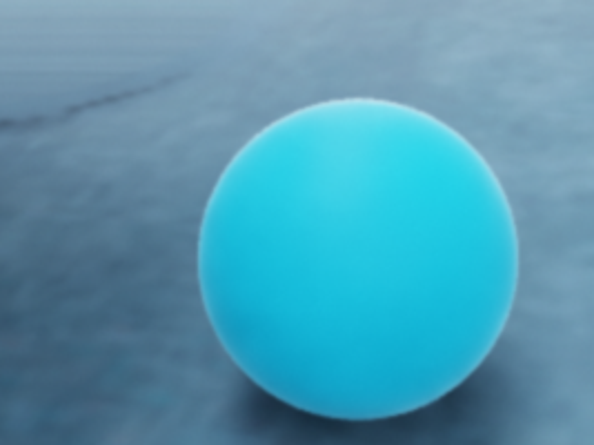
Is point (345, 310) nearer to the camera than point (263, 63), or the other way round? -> Point (345, 310)
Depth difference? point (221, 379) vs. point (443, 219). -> Roughly 4.8 cm
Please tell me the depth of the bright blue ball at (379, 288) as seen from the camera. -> Roughly 20.0 cm
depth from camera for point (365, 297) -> Roughly 20.0 cm
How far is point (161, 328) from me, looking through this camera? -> Roughly 26.9 cm
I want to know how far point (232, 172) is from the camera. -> Roughly 22.0 cm
